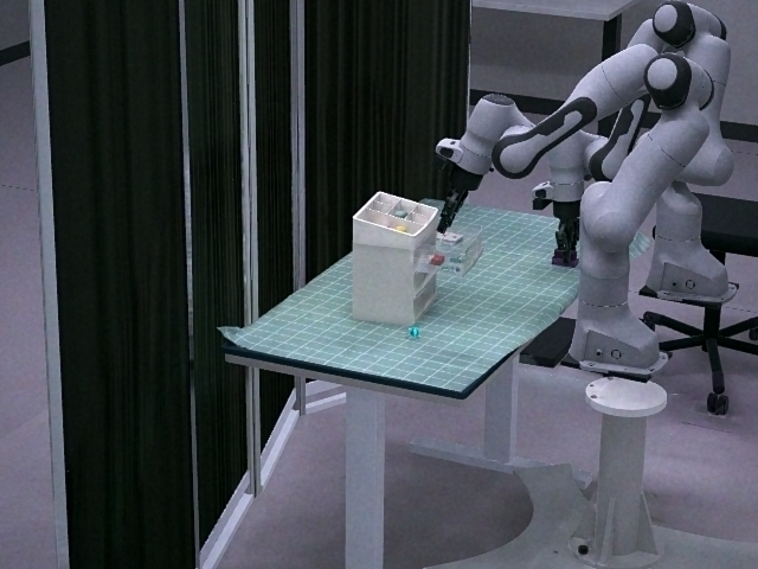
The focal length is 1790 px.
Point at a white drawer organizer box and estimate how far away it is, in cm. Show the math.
Location: (405, 287)
Edge pixels: (353, 253), (471, 269)
Size in the image = sqrt((471 - 353)^2 + (269 - 253)^2) = 119 px
True size ≈ 27.9 cm
Distance from the camera = focal length * true size / size in the image = 1790 * 27.9 / 119 = 419.7 cm
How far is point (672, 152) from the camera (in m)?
3.842
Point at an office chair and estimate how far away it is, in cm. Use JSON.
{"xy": [708, 341], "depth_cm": 572.4}
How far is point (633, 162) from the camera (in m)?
3.876
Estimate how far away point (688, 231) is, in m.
4.375
